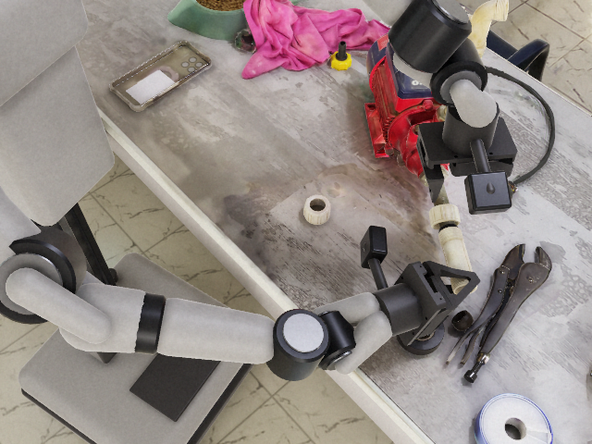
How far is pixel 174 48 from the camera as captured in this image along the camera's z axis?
3.734ft

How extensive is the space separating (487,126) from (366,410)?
1.233 meters

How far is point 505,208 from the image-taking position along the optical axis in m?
0.679

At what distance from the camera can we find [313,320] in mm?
701

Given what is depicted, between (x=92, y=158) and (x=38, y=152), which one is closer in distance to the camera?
(x=38, y=152)

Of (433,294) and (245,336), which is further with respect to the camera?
(433,294)

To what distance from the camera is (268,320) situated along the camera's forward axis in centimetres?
70.0

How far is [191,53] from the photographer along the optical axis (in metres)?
1.136

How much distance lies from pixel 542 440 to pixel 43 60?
0.748 meters

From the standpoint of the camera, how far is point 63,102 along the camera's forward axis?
2.942ft

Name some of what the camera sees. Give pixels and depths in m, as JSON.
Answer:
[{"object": "cream threaded coupling", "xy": [455, 252], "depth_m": 0.829}, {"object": "white coupling nut", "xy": [439, 214], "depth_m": 0.863}, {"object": "small black hollow cylinder", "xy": [465, 319], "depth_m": 0.829}, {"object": "dark locking pliers", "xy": [518, 288], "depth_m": 0.868}, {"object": "cream plastic nut", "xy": [321, 218], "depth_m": 0.928}]

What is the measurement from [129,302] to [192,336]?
73mm

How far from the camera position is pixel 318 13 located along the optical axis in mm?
1171

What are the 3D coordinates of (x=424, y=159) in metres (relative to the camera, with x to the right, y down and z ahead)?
(0.151, -0.074, 0.760)

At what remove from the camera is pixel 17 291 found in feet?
1.976

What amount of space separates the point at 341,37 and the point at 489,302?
1.808ft

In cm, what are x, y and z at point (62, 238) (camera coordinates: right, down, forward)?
(-24.0, 1.7, 66.2)

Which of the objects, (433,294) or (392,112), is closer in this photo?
(433,294)
